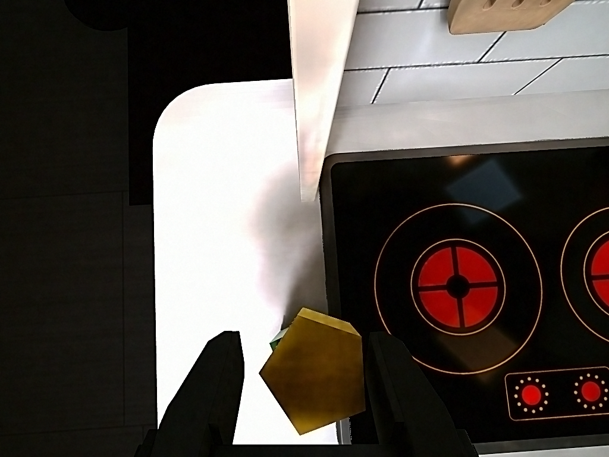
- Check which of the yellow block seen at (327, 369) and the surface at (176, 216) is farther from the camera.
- the surface at (176, 216)
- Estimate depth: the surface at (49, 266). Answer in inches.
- about 28.8 in
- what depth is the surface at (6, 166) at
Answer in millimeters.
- about 757 mm
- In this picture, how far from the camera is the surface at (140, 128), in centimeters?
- about 76.1 cm
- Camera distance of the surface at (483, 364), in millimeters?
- about 174 mm
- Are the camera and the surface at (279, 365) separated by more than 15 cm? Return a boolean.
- false
